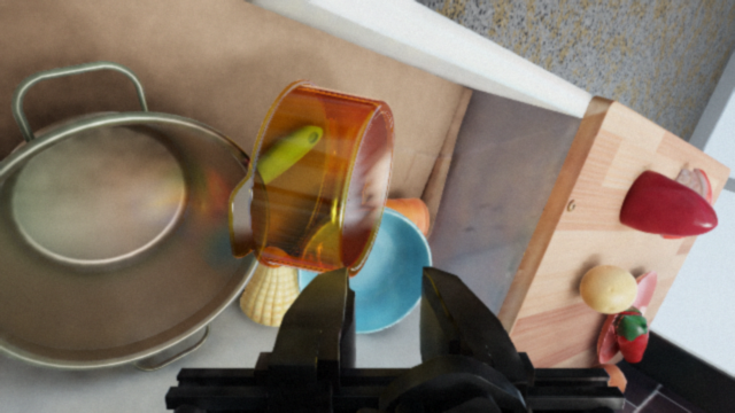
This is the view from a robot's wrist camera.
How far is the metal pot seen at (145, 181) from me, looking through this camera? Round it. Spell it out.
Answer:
seven inches
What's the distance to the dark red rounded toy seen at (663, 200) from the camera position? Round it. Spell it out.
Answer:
twelve inches
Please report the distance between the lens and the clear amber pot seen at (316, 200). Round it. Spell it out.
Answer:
six inches
